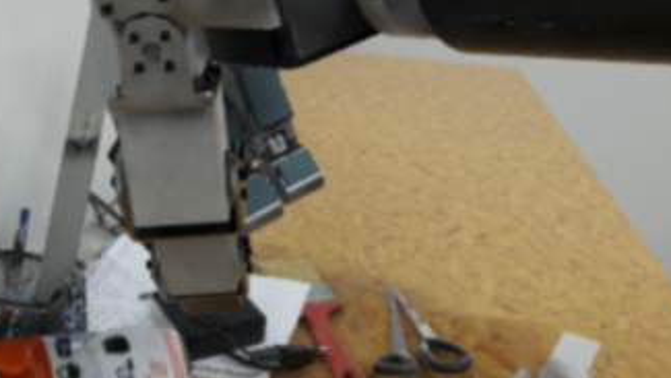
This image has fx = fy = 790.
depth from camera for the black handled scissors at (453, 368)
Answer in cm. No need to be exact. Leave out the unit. 63
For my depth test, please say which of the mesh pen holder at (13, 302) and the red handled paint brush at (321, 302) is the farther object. red handled paint brush
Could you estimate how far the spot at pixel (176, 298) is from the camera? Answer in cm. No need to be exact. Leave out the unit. 31
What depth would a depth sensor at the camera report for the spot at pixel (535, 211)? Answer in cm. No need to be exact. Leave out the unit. 103
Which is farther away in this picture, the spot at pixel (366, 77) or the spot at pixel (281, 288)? spot at pixel (366, 77)
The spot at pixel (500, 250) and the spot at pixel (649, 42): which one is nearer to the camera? spot at pixel (649, 42)
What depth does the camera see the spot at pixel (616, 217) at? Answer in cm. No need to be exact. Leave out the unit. 104
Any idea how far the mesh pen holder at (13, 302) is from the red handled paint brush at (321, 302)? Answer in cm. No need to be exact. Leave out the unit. 30
